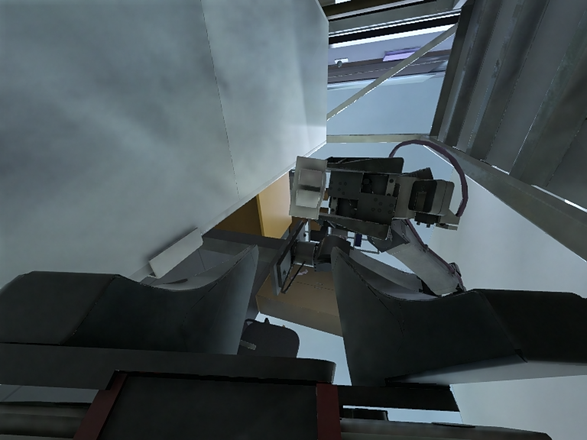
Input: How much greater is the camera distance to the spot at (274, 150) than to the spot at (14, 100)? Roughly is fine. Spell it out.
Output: Thirty centimetres.
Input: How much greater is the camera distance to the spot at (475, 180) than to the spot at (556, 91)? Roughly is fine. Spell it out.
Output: Eleven centimetres.
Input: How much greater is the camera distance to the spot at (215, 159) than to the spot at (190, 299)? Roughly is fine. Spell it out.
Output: Nineteen centimetres.
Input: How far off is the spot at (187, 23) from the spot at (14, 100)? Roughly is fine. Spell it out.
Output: Sixteen centimetres.
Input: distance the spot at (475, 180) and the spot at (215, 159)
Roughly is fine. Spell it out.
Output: Forty-four centimetres.
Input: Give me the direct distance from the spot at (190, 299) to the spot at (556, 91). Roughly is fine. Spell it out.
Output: Forty-five centimetres.
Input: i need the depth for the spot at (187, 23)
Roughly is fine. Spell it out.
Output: Nineteen centimetres.
